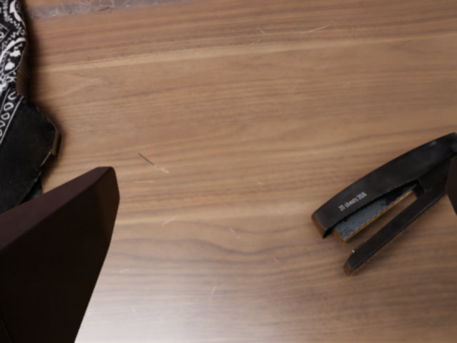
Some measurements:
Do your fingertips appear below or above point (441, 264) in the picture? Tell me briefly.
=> The fingertips appear above point (441, 264) in the picture.
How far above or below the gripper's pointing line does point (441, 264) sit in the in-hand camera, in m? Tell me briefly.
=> You need 0.186 m down.
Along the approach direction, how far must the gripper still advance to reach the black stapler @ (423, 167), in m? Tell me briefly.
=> 0.219 m more.
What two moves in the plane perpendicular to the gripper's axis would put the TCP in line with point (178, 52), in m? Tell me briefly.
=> Move 0.074 m left and 0.045 m down.
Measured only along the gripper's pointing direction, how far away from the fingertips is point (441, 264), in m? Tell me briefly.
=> Point (441, 264): 0.186 m.
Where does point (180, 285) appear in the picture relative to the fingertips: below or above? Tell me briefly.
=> Point (180, 285) appears below the fingertips in the picture.
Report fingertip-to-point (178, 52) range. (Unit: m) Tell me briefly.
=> 0.371 m in a straight line.
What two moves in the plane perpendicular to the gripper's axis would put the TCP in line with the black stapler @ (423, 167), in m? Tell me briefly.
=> Go 0.147 m right and 0.109 m down.
